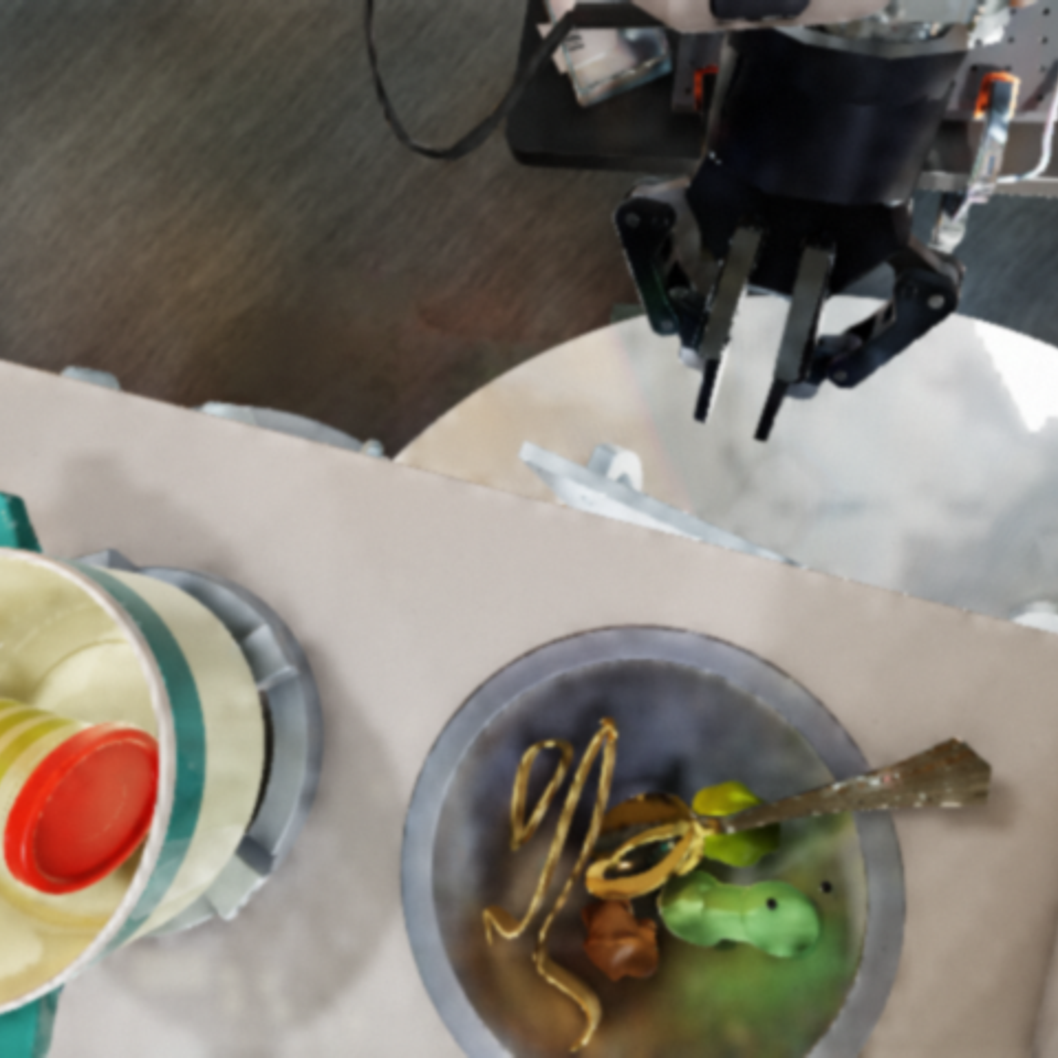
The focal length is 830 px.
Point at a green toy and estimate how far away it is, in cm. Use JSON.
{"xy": [772, 920], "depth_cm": 28.1}
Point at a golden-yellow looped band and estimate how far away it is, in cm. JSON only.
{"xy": [596, 869], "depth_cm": 30.9}
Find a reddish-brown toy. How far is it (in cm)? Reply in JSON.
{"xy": [624, 935], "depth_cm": 31.6}
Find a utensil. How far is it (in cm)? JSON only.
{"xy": [909, 781], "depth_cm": 24.5}
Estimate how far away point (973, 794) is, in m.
0.235
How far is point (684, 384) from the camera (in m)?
0.756
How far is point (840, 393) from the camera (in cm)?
73.1
